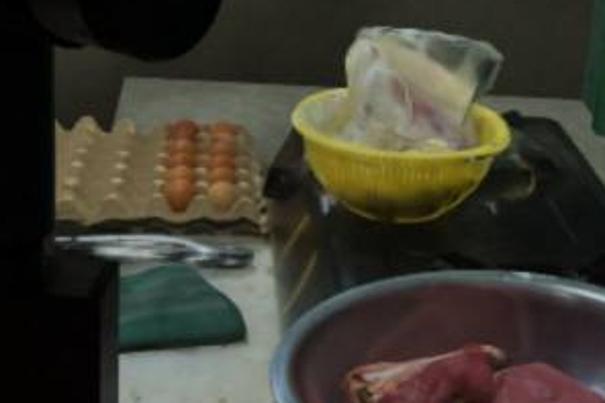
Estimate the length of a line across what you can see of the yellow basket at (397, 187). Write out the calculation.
Physical span ≈ 18.2 cm
Edges: (304, 148), (488, 168)
Span in the image = √((488 - 304)² + (168 - 148)²) = 185 px
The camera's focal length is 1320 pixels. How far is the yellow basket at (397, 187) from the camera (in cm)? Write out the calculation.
Depth = focal length × physical span / span in the image = 1320 × 18.2 / 185 = 129.9 cm
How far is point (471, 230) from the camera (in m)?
1.324
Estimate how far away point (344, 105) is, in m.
1.406
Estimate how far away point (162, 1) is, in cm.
46.3
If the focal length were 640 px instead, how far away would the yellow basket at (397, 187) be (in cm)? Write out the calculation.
Depth = focal length × physical span / span in the image = 640 × 18.2 / 185 = 63.0 cm
